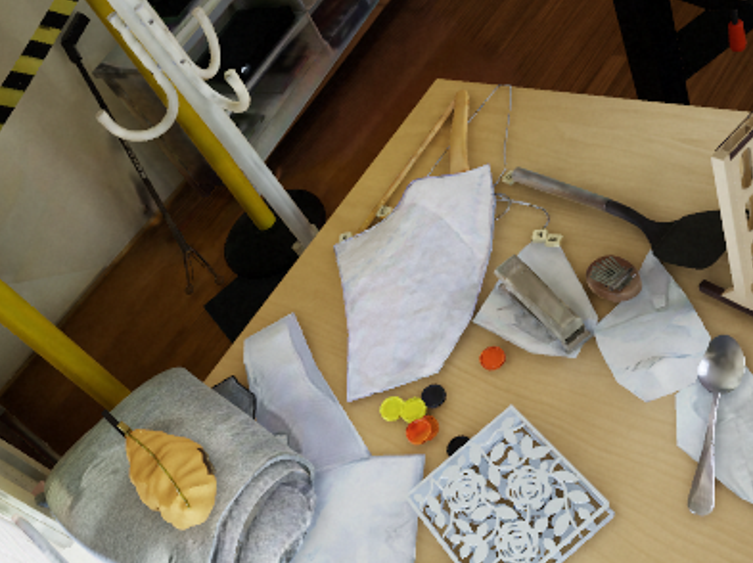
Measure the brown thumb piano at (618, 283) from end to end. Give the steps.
Physical size ≈ 6.6 cm
Edge pixels: (595, 260), (633, 298)
Apparent size = √((633 − 595)² + (298 − 260)²) = 54 px
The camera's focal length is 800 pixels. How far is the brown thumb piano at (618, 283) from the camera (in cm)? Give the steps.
Depth = focal length × physical size ÷ apparent size = 800 × 6.6 ÷ 54 = 97.8 cm
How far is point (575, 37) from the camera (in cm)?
247.9
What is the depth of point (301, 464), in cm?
98.3
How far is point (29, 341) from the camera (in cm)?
158.1
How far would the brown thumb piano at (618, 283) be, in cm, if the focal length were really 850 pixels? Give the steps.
Depth = focal length × physical size ÷ apparent size = 850 × 6.6 ÷ 54 = 103.9 cm
